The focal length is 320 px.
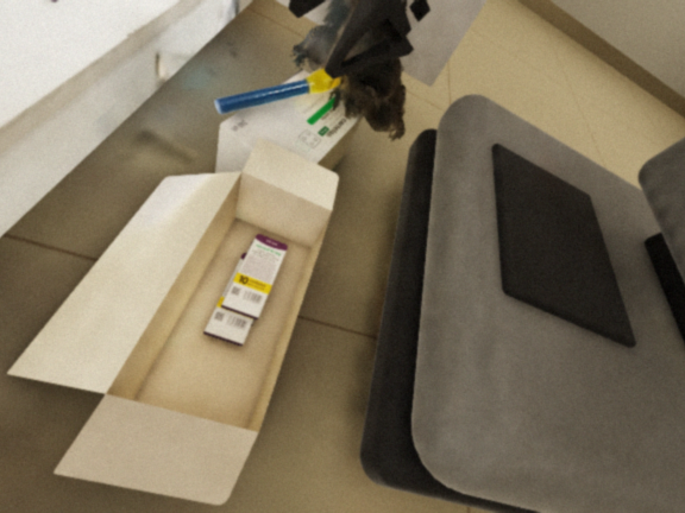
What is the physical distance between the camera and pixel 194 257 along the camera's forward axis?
30.0cm

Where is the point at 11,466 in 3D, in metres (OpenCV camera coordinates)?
(-0.247, 0.157, 0.254)

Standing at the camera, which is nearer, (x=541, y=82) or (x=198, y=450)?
(x=198, y=450)

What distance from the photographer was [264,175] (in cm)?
35.2

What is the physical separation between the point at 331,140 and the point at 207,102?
22.2cm

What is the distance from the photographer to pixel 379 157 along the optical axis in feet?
1.913

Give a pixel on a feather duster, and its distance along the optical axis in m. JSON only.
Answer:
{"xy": [382, 106], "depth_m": 0.431}

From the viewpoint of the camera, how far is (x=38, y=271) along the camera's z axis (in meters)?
0.319

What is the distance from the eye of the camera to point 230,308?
0.348 meters

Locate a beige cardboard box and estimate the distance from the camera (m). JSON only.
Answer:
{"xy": [131, 314], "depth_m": 0.260}

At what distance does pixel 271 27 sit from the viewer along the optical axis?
25.71 inches

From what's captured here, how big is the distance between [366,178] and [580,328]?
1.239 feet

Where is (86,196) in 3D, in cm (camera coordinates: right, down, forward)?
(-28.0, -6.6, 36.8)

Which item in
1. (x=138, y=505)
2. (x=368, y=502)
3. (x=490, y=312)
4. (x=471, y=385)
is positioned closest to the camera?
(x=471, y=385)

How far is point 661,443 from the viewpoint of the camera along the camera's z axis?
0.236m

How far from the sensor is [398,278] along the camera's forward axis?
0.355m

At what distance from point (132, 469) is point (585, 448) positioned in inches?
11.58

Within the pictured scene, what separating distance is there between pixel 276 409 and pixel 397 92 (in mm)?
427

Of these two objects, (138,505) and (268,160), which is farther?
(268,160)
